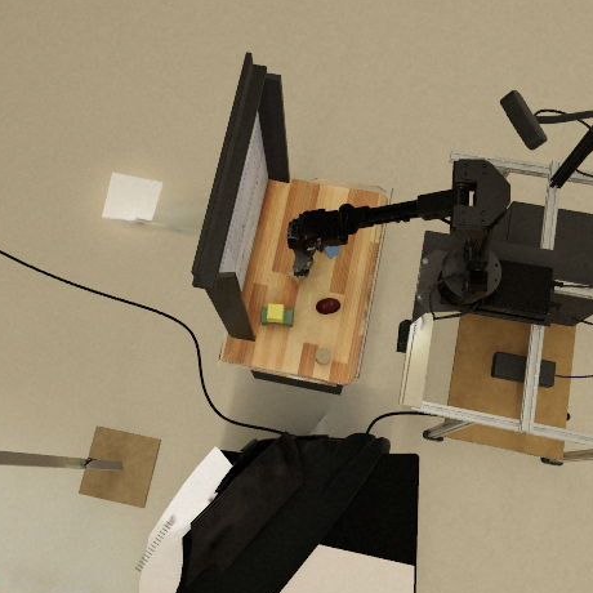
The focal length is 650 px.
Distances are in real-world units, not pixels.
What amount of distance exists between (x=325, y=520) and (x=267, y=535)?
109 millimetres

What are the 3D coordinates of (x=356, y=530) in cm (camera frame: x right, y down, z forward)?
(11.0, 43.2, 119.6)

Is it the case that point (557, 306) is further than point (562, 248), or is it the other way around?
point (562, 248)

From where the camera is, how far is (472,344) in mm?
1604

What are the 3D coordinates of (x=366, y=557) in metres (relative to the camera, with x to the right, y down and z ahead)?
(0.128, 0.475, 1.179)

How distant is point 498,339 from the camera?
1.606 meters

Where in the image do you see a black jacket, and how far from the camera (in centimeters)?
(271, 490), 117.6 centimeters

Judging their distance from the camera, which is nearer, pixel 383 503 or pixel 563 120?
pixel 563 120

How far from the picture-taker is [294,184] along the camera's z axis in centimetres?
133.3

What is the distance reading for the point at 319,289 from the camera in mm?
1271

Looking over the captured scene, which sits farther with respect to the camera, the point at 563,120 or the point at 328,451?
the point at 328,451

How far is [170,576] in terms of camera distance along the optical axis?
1.178 meters

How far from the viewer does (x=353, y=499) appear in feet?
3.974

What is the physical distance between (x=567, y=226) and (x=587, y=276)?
0.112m

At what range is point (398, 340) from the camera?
1.261 meters

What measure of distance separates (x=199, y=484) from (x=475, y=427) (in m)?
0.691

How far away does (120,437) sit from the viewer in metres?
1.717

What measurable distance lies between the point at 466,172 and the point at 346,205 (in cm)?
19.3
